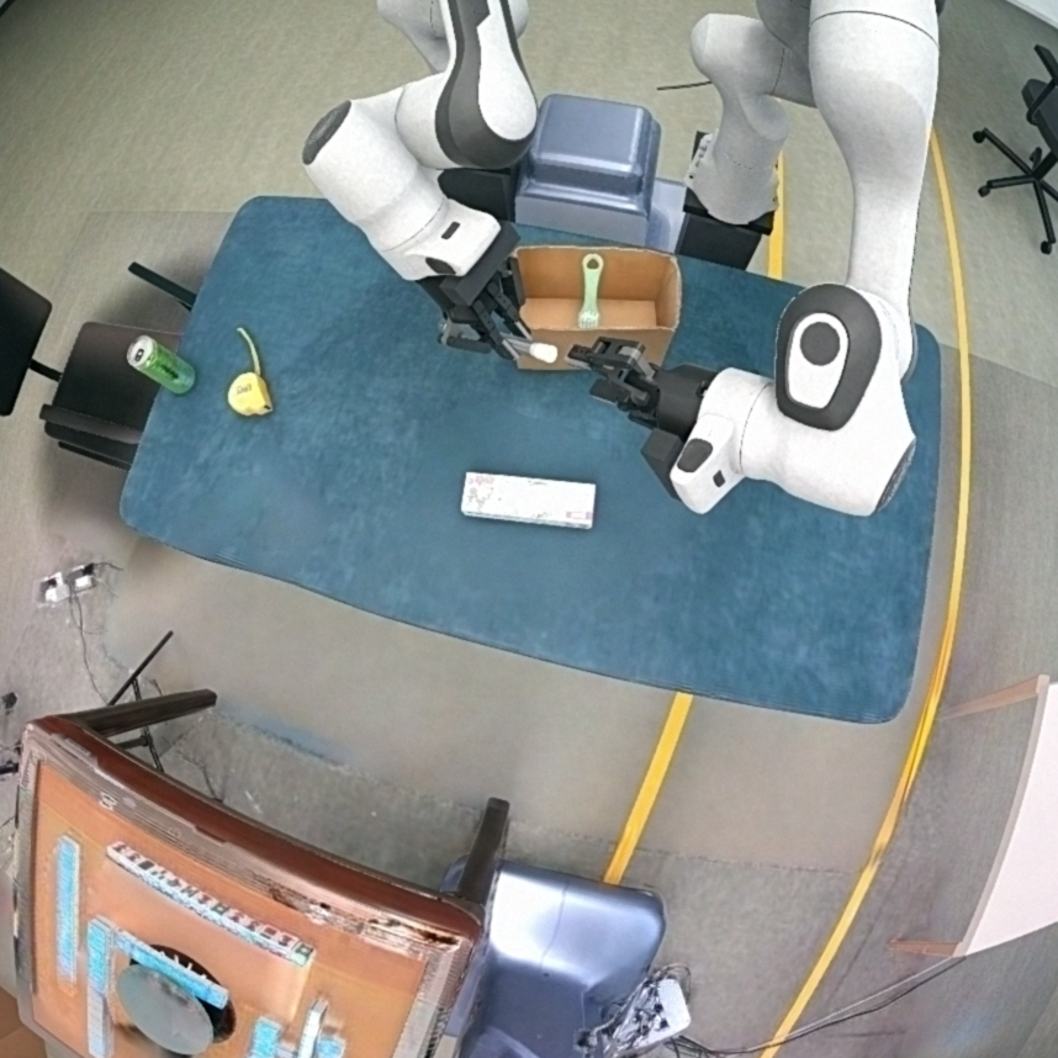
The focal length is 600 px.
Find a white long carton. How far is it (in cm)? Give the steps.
Location: (480, 496)
Edge pixels: (463, 493), (594, 506)
Apparent span = √((594 - 463)² + (506 - 493)²) = 132 px
True span ≈ 19.0 cm
Depth = focal length · true span / apparent span = 600 · 19.0 / 132 = 86.4 cm
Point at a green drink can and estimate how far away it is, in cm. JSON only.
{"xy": [146, 360], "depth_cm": 89.4}
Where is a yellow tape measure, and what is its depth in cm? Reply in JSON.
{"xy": [253, 397], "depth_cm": 97.0}
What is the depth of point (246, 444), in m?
0.99
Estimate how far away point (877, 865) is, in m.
1.26
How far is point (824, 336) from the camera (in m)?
0.38
